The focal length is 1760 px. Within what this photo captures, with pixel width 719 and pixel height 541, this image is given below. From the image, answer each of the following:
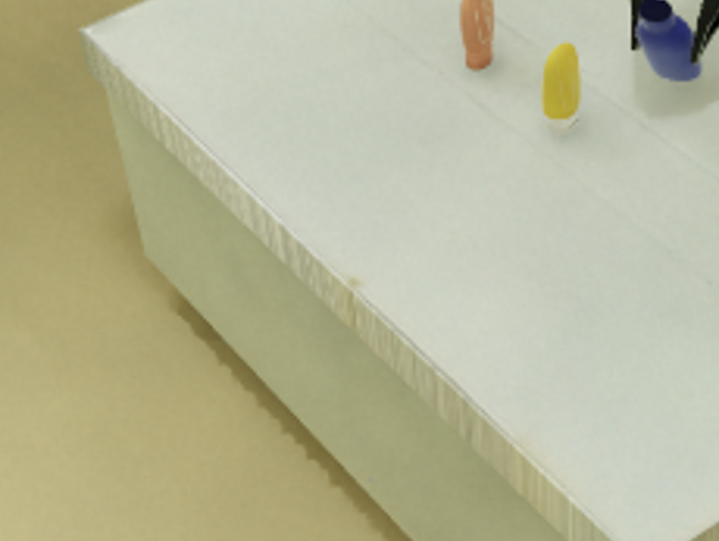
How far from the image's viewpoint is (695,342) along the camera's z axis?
58.29 inches

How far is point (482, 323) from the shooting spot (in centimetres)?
151.9

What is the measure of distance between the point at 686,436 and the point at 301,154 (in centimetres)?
49.7

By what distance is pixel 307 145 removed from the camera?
1711 millimetres

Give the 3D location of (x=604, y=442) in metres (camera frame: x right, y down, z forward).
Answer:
(0.198, 0.139, 1.412)

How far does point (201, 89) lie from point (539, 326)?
0.480m

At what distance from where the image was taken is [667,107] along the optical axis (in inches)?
67.09

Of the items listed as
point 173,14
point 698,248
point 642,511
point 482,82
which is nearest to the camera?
point 642,511

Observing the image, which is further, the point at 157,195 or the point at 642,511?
the point at 157,195

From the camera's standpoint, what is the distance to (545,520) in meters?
1.459

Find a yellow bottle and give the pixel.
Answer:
(561, 85)

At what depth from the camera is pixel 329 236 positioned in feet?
5.300

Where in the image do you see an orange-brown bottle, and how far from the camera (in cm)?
(482,4), 172.0 cm

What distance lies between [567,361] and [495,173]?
250 millimetres

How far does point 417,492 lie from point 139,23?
588mm

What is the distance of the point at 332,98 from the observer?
175.9 cm

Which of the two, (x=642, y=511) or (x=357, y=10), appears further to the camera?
(x=357, y=10)

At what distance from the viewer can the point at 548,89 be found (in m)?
1.643

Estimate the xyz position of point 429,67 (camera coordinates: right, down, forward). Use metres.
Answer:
(0.071, -0.207, 1.782)

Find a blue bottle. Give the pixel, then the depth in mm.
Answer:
[658, 23], 1560 mm
